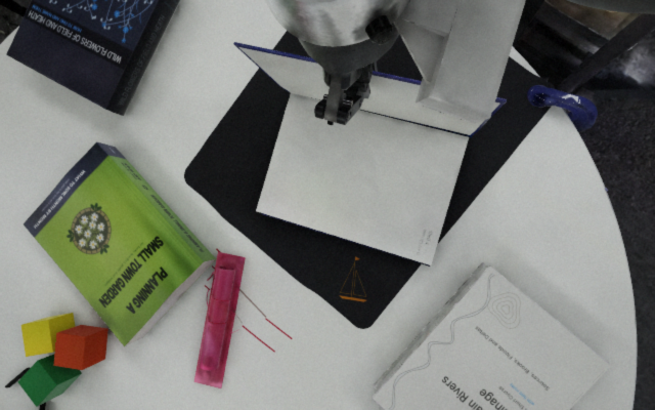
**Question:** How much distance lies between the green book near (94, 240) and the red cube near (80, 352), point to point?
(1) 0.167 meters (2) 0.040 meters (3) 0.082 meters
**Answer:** 1

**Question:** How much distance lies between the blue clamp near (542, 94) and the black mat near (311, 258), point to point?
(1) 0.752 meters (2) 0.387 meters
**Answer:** 2

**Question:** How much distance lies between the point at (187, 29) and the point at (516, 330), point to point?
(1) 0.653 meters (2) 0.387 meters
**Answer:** 1

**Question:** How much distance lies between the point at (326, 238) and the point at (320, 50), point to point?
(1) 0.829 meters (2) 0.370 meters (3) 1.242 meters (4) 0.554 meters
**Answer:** 2

